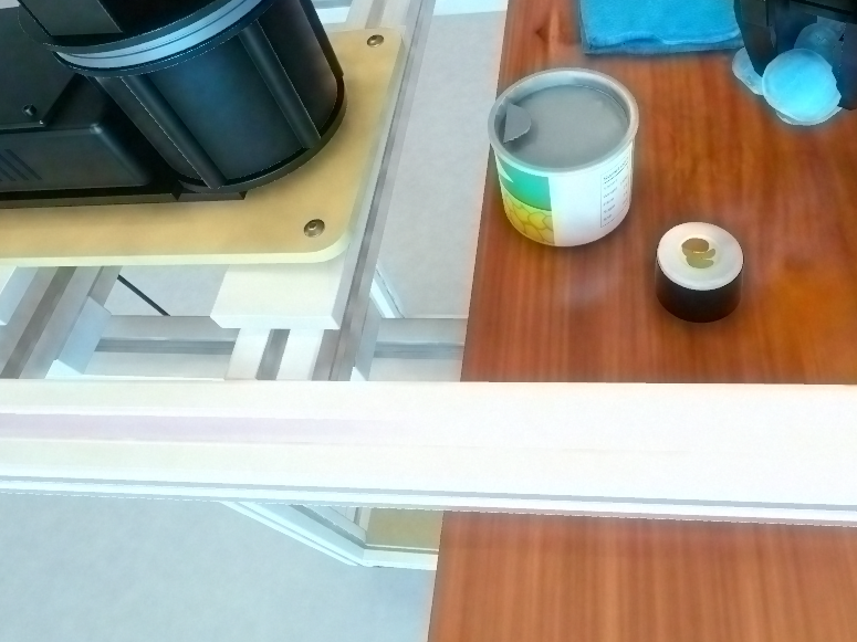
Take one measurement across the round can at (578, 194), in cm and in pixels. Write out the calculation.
True size ≈ 6.0 cm
Edges: (503, 202), (631, 189)
Apparent size = √((631 - 503)² + (202 - 189)²) = 129 px
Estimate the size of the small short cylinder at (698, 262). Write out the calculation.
True size ≈ 4.3 cm
Edges: (696, 322), (701, 222)
Apparent size = √((701 - 696)² + (322 - 222)²) = 100 px
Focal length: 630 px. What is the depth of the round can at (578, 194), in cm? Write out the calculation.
Distance = focal length × true size / apparent size = 630 × 6.0 / 129 = 29.3 cm
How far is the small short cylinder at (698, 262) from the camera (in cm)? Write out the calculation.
Distance = focal length × true size / apparent size = 630 × 4.3 / 100 = 27.1 cm
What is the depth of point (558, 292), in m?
0.29
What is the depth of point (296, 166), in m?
0.27
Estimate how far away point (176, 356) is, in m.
0.32
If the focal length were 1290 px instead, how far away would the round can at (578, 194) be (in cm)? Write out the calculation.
Distance = focal length × true size / apparent size = 1290 × 6.0 / 129 = 60.0 cm
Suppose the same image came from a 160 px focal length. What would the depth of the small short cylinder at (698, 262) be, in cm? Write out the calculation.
Distance = focal length × true size / apparent size = 160 × 4.3 / 100 = 6.9 cm
